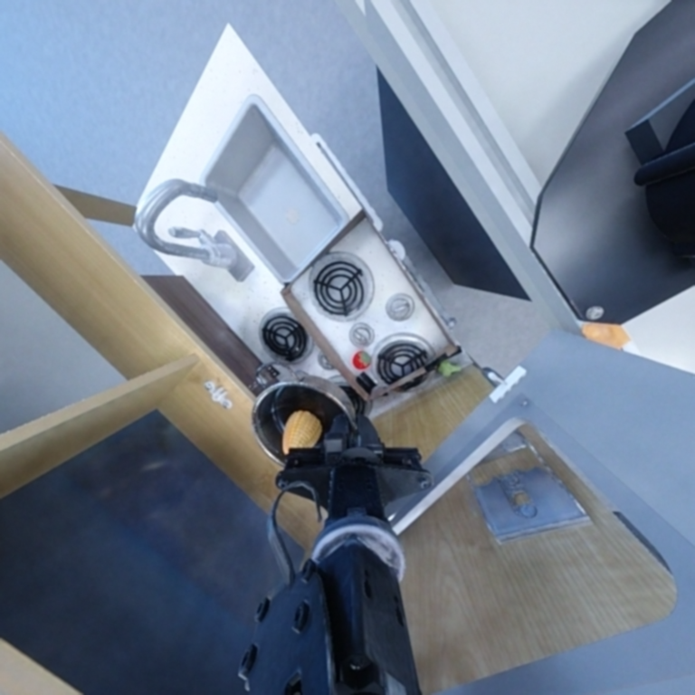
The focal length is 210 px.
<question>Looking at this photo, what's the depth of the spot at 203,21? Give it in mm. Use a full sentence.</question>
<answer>The z-distance from the camera to the spot at 203,21 is 784 millimetres.</answer>
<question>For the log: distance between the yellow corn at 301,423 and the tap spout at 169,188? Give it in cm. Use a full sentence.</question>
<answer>The actual distance between the yellow corn at 301,423 and the tap spout at 169,188 is close to 32.3 centimetres.</answer>
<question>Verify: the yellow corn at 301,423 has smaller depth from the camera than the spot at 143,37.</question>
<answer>yes</answer>
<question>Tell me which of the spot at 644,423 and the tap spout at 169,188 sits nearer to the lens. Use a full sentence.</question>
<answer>Of the spot at 644,423 and the tap spout at 169,188, the one in front from the camera's view is the spot at 644,423.</answer>
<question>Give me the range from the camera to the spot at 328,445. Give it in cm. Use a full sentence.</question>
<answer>Seen from the camera, the spot at 328,445 lies at a depth of 14.8 centimetres.</answer>
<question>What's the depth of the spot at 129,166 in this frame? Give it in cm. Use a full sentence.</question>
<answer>The distance between the lens and the spot at 129,166 is 100.9 centimetres.</answer>
